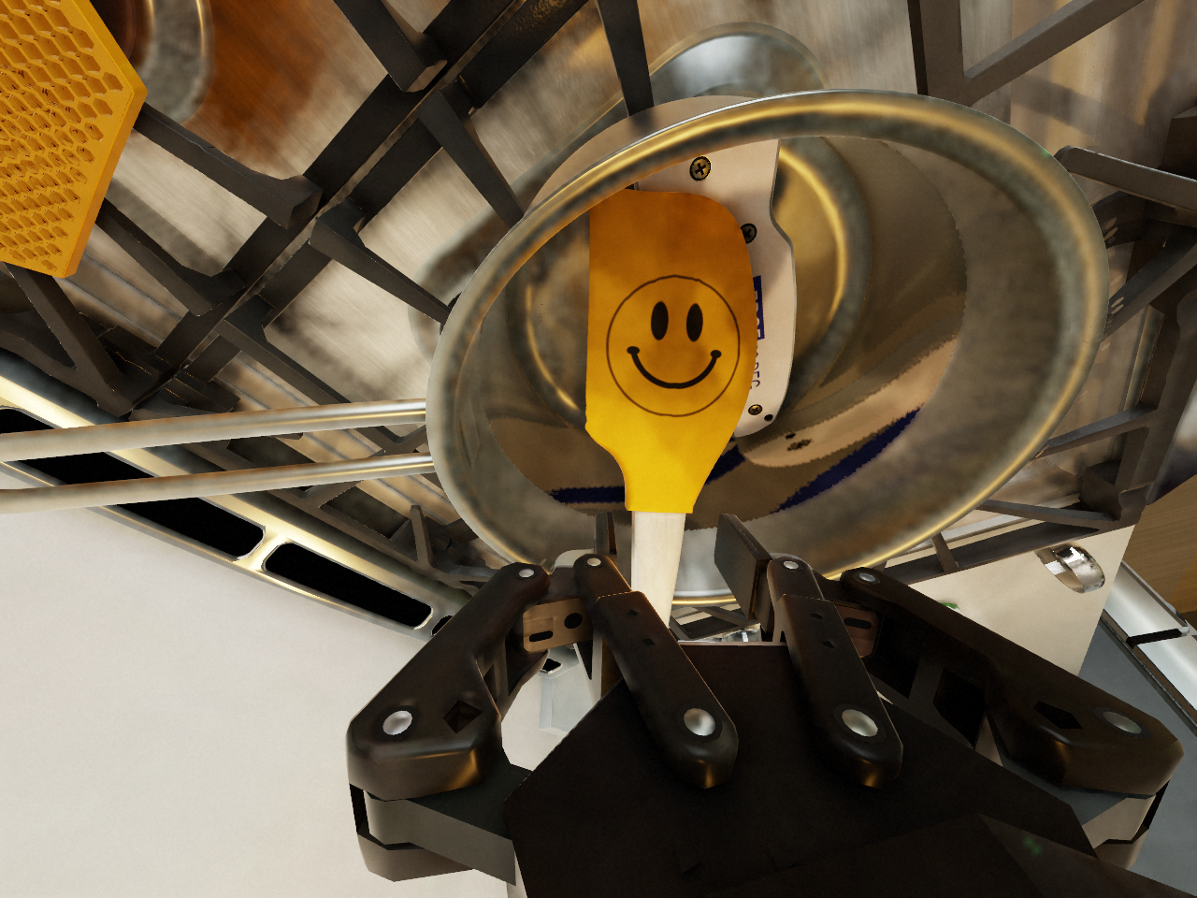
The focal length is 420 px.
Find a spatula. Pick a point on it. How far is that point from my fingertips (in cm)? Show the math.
Where the fingertips would meet: pixel (663, 535), depth ~ 16.7 cm
Spatula: pixel (684, 374), depth ~ 14.8 cm
Ahead = object depth - fingertip depth = 14.8 - 16.7 = -1.9 cm
Right of the fingertips ~ 0.5 cm
Down from the fingertips ~ -6.1 cm
Distance = sqrt(ahead**2 + right**2 + down**2) = sqrt((-1.9)**2 + 0.5**2 + (-6.1)**2) = 6.4 cm
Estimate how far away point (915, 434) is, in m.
0.15
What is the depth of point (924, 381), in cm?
15.2
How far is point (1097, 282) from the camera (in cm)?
8.5
